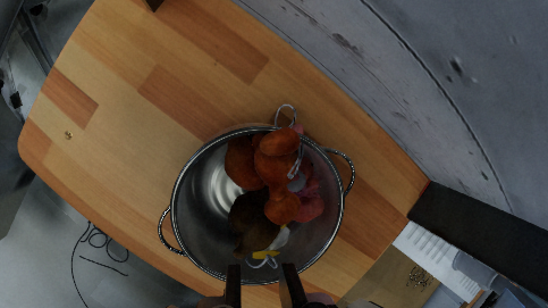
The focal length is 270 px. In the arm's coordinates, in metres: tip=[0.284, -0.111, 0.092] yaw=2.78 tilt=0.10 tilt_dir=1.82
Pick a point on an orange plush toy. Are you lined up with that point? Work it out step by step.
Orange plush toy: pixel (249, 158)
Going straight down, the gripper lands at: (252, 239)
Gap right in the image ≈ -0.002 m
Gap up in the image ≈ 0.055 m
Image right, in the arm's axes = (cos(yaw), sin(yaw)) = (cos(2.78), sin(2.78)) = (-0.935, 0.354)
Image up, in the arm's axes = (-sin(yaw), cos(yaw)) = (-0.354, -0.935)
Move = gap right × image right + gap up × image up = -0.002 × (-0.935, 0.354) + 0.055 × (-0.354, -0.935) = (-0.018, -0.052) m
Target = tip + move = (0.284, -0.111) + (-0.018, -0.052) = (0.266, -0.163) m
Distance to move = √((-0.018)² + (-0.052)²) = 0.055 m
Lined up (within 0.02 m)? 0.055 ≥ 0.02, so no
